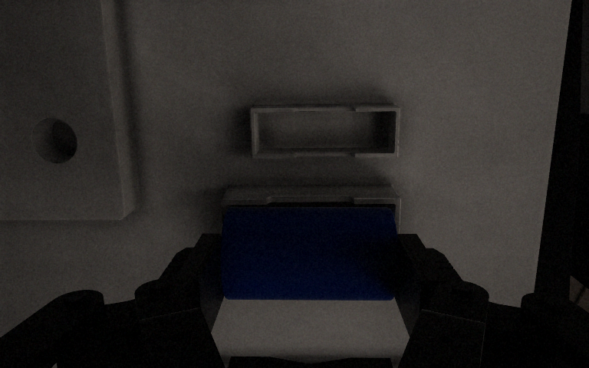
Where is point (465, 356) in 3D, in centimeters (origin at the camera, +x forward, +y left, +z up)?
(7.6, -2.9, -2.9)

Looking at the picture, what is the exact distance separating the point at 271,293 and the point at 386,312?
69mm

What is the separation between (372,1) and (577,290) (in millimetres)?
1157

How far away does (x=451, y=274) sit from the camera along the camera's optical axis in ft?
0.42

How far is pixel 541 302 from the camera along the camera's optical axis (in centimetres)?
10.1

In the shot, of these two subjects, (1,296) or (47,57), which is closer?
(47,57)

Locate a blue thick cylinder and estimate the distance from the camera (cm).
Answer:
[324,271], 14.5 cm

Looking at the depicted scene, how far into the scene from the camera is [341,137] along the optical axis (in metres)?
0.18

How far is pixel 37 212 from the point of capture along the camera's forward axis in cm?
17.5

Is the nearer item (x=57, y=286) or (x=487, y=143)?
(x=487, y=143)

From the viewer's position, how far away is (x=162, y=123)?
7.02 inches

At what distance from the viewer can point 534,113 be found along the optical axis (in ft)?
0.57

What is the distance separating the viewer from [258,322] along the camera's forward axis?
0.654ft

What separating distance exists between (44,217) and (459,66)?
0.557ft

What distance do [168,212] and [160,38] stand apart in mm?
69

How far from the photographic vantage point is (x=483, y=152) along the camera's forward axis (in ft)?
0.58

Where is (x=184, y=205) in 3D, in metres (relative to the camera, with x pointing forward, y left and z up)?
(0.187, 0.046, -0.009)

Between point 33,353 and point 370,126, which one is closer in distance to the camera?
point 33,353
